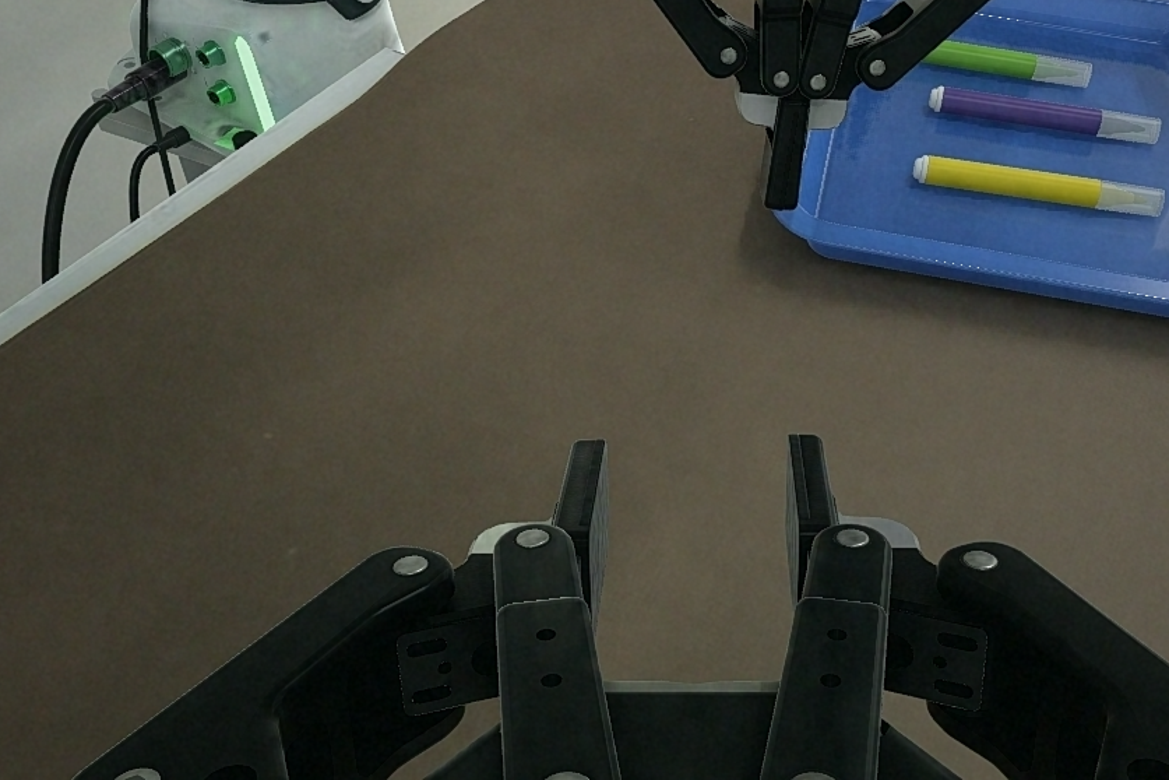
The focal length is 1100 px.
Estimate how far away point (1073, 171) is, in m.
0.635
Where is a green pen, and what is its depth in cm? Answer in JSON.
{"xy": [967, 52], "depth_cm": 69.8}
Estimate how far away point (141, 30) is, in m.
0.761
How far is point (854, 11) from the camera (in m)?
0.325
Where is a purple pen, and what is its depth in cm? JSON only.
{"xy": [990, 111], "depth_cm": 65.8}
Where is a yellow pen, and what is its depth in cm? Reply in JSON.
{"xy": [1002, 179], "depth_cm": 60.4}
